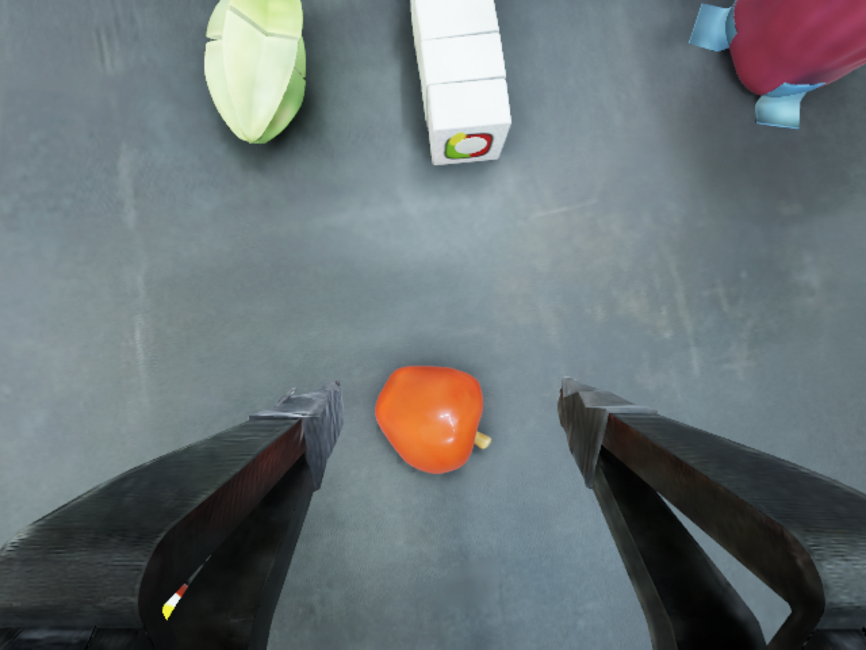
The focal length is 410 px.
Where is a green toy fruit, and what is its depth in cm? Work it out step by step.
Pixel: (251, 58)
Endpoints: (229, 127), (270, 36)
Span in the image = sqrt((270 - 229)**2 + (127 - 36)**2) = 100 px
True span ~ 4.7 cm
Depth = focal length * true span / span in the image = 410 * 4.7 / 100 = 19.3 cm
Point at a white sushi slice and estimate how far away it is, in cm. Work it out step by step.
Pixel: (481, 132)
Endpoints: (429, 125), (509, 118)
Span in the image = sqrt((509 - 429)**2 + (125 - 118)**2) = 80 px
True span ~ 3.7 cm
Depth = focal length * true span / span in the image = 410 * 3.7 / 80 = 19.0 cm
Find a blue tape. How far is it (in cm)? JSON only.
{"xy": [781, 109], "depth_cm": 23.0}
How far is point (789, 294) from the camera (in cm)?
22.3
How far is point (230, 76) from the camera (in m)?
0.187
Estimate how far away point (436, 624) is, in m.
0.207
